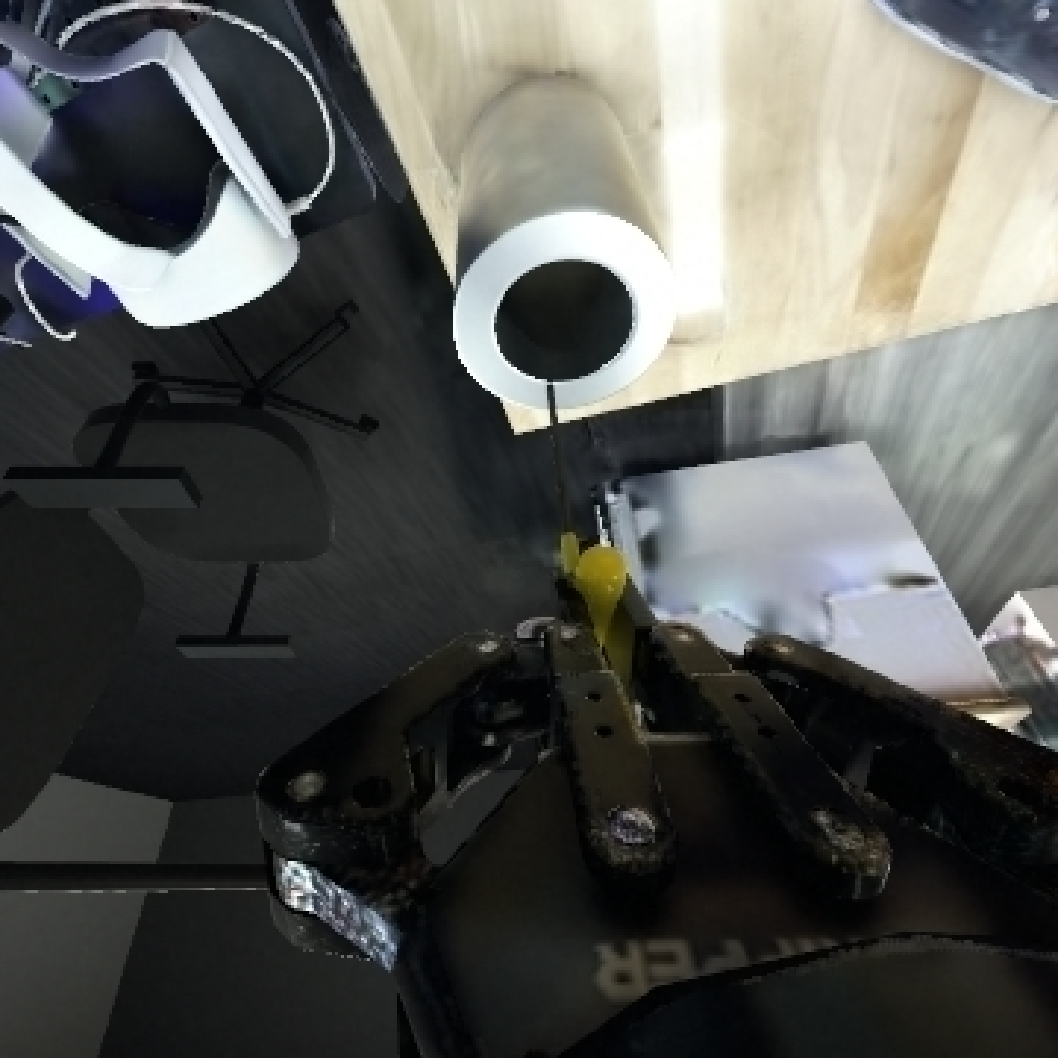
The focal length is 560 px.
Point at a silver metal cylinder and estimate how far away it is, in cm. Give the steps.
Location: (592, 327)
Edge pixels: (564, 76), (564, 408)
Size in pixels = 408 - 76 = 332 px
Actual size ≈ 17.5 cm
Depth = focal length · actual size / size in pixels = 560 · 17.5 / 332 = 29.5 cm
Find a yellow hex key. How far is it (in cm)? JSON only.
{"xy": [609, 562], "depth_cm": 14.6}
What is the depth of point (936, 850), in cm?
7.5
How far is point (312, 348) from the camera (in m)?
1.349
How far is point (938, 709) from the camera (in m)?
0.101
